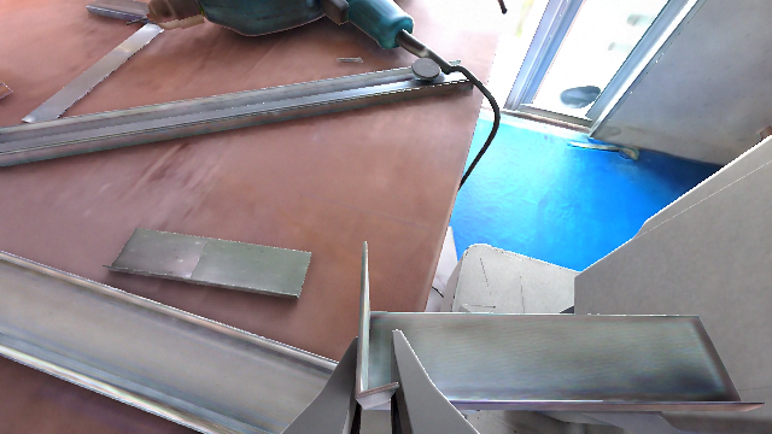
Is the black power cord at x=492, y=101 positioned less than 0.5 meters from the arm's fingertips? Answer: yes
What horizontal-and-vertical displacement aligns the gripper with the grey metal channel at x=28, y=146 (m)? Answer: left 0.295 meters / up 0.038 meters
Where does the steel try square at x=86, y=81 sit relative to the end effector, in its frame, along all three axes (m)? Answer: left 0.294 meters / up 0.090 meters / forward 0.259 meters
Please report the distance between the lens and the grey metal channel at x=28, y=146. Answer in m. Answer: 0.261 meters
